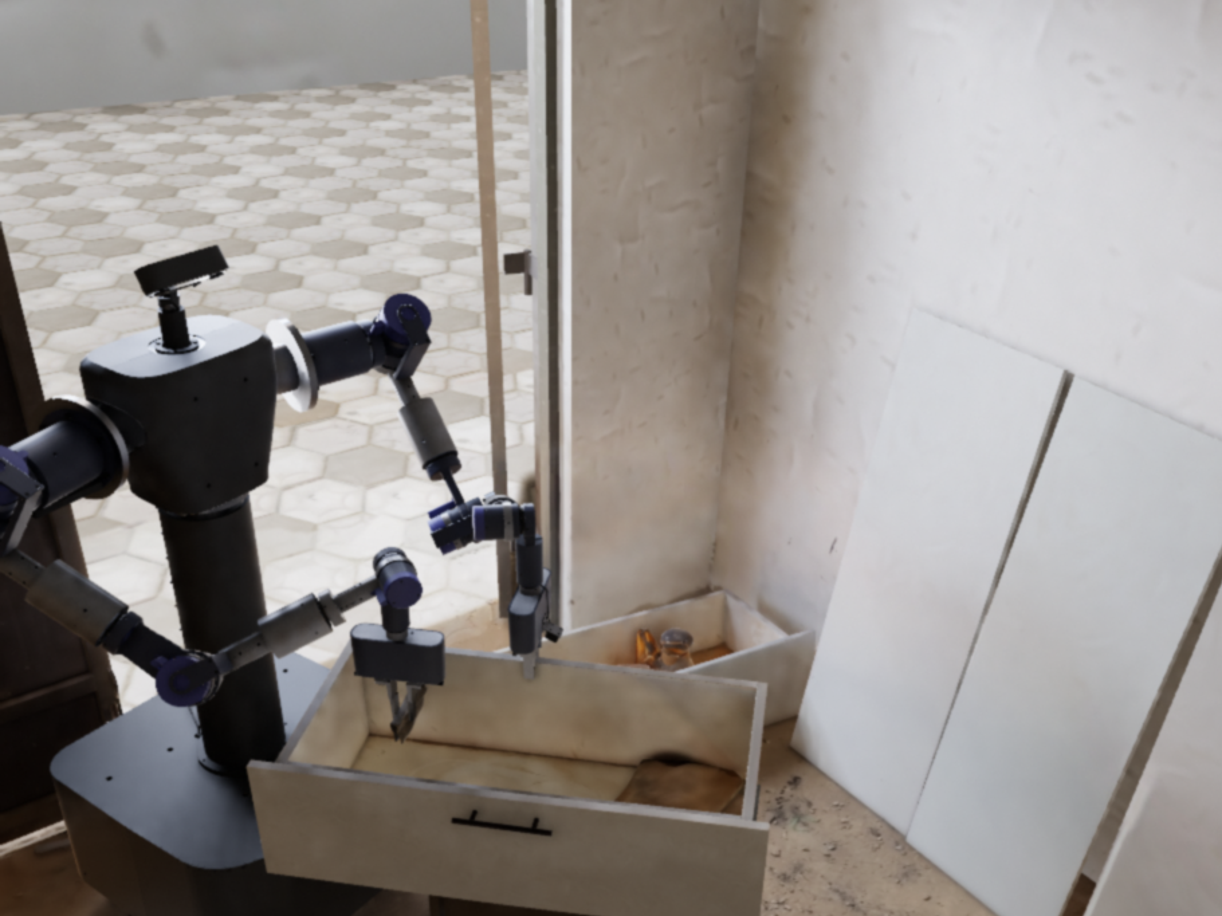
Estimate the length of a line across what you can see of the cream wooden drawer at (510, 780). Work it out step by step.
Actual size: about 78.5 cm
Opposite edges: (279, 754), (757, 809)
Size in pixels = sqrt((757 - 279)^2 + (809 - 754)^2) = 481 px
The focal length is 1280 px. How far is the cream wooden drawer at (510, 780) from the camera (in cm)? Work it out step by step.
Distance = focal length * actual size / size in pixels = 1280 * 78.5 / 481 = 208.9 cm
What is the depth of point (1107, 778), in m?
2.63
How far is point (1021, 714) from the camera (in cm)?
277.6
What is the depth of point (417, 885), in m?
2.14
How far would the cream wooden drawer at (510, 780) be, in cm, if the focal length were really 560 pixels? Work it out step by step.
Distance = focal length * actual size / size in pixels = 560 * 78.5 / 481 = 91.4 cm
